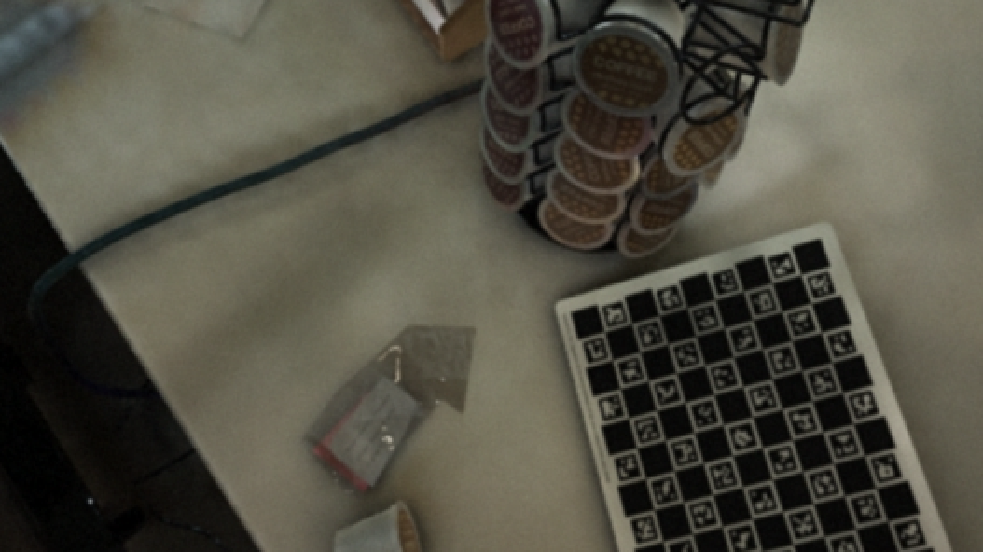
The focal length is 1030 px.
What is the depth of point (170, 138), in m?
0.78
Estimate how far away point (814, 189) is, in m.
0.78
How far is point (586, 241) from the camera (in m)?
0.68
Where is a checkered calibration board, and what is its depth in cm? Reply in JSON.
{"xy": [692, 396], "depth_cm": 69.2}
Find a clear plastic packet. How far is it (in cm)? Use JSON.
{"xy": [409, 360], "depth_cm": 70.1}
